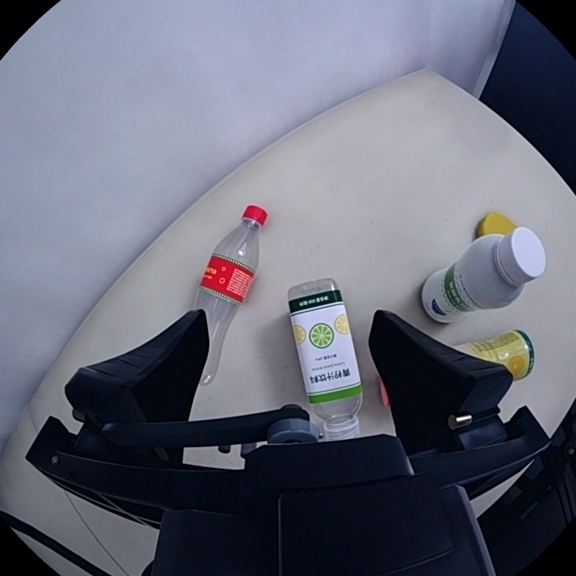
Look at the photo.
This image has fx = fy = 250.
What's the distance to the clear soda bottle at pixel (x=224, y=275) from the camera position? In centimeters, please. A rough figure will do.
Approx. 28 centimeters.
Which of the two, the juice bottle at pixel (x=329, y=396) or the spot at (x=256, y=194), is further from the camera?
The spot at (x=256, y=194).
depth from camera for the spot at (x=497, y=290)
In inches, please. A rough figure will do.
Approx. 6 inches.
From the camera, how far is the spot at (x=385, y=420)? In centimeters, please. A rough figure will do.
Approx. 26 centimeters.
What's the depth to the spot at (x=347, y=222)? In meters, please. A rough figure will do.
Approx. 0.33 meters.
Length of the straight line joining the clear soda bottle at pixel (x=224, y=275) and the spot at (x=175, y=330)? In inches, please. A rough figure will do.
Approx. 8 inches.
